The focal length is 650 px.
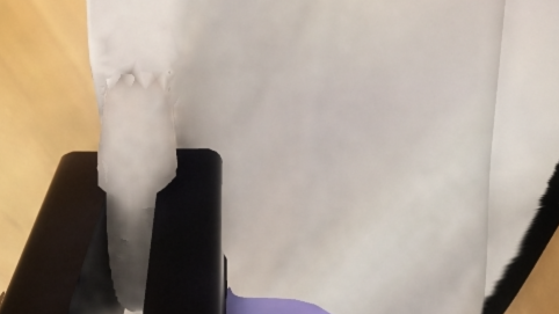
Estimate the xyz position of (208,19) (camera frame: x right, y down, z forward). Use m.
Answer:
(-0.010, -0.019, 0.088)

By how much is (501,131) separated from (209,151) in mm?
117

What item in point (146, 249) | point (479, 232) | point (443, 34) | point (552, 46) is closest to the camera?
point (146, 249)

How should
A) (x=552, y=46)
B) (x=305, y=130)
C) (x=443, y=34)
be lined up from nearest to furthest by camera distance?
(x=305, y=130), (x=443, y=34), (x=552, y=46)

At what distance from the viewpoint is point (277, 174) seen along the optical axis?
4.81 inches

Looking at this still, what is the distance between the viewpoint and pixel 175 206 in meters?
0.072

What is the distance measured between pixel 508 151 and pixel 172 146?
13.0 cm

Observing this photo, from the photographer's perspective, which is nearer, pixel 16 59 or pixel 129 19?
pixel 129 19

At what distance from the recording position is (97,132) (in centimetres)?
17.4

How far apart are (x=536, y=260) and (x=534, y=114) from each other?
0.172ft

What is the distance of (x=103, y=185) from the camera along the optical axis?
74 millimetres

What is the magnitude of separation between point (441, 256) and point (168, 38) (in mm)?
127

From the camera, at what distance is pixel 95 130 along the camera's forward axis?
6.82 inches

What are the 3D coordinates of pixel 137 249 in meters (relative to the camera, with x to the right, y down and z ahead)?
(-0.017, 0.011, 0.075)

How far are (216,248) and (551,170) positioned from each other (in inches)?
5.80

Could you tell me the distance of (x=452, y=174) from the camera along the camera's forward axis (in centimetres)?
17.4

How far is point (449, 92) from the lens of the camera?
15.7 cm

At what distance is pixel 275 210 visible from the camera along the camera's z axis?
12.6 cm

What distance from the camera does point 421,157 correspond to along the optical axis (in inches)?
6.31

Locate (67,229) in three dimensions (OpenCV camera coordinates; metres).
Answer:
(-0.022, 0.008, 0.067)

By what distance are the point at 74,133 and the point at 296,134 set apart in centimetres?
7.8

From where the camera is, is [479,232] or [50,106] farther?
[479,232]

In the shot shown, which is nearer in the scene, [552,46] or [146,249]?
[146,249]
